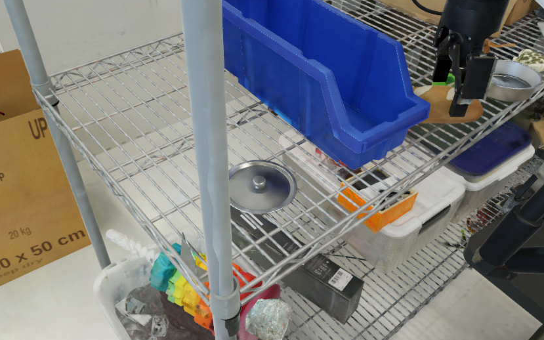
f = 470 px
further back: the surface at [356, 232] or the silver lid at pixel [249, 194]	surface at [356, 232]
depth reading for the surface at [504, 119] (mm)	778
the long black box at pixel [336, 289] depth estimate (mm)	1052
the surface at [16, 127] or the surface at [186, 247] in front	surface at [186, 247]
